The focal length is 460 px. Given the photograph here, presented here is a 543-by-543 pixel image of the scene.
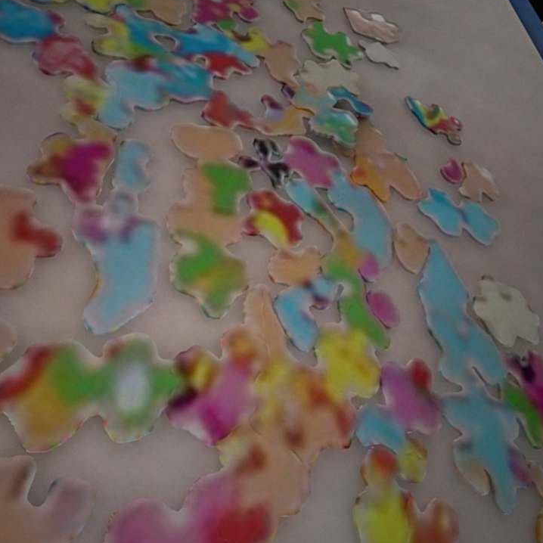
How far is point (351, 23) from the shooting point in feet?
0.770

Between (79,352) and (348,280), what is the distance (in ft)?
0.271

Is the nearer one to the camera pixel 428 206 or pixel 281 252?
pixel 281 252

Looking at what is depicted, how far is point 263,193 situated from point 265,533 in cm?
9.8

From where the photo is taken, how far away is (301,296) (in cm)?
13.6

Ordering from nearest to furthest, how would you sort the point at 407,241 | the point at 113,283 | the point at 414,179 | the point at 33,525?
the point at 33,525 → the point at 113,283 → the point at 407,241 → the point at 414,179

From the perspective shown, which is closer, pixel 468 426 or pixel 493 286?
pixel 468 426

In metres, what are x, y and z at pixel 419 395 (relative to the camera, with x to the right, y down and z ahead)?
(0.043, 0.036, 0.135)

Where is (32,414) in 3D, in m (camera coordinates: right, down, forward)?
(-0.050, 0.030, 0.093)

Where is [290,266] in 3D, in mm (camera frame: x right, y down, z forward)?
(6, -1, 140)

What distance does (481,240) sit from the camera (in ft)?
0.607

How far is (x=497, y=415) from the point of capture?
14.3 cm

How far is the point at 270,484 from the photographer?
0.105m

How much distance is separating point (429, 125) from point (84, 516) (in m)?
0.202

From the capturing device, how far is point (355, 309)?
0.142 meters

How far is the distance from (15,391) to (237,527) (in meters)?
0.055

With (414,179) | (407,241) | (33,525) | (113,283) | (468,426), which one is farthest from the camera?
(414,179)

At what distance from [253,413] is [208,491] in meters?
0.021

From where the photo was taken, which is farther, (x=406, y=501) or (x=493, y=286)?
(x=493, y=286)

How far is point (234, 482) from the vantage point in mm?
102

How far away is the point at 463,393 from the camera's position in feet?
0.465

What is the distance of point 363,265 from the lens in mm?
153

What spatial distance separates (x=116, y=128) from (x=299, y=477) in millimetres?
113
